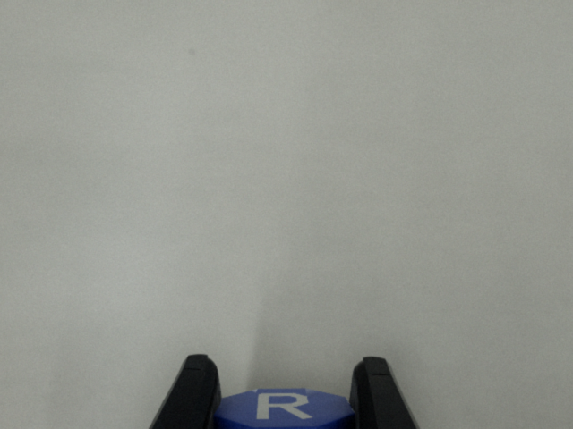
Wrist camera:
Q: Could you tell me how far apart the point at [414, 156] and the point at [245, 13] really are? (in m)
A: 0.058
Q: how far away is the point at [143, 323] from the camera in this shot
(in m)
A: 0.128
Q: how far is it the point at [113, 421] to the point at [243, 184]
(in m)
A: 0.065
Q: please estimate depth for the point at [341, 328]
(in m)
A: 0.129
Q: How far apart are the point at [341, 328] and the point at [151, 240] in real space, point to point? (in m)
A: 0.052
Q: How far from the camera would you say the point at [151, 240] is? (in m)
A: 0.131
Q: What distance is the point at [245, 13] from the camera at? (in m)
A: 0.139
